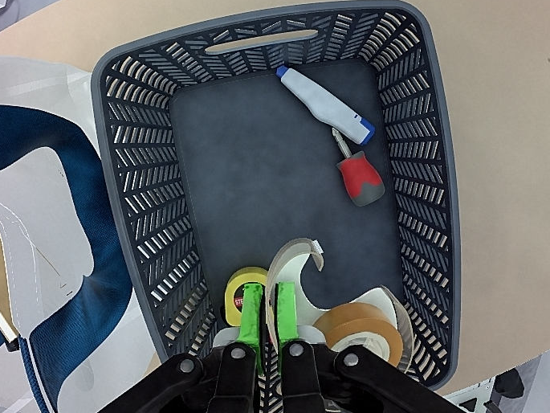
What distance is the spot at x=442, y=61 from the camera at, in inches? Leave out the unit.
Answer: 11.4
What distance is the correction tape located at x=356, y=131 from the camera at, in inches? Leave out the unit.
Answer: 11.1
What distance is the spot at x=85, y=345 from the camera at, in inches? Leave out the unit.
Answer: 5.3
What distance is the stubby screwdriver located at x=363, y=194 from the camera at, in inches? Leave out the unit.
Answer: 10.7
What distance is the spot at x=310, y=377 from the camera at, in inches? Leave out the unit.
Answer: 3.5
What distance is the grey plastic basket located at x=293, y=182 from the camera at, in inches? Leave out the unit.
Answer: 12.1
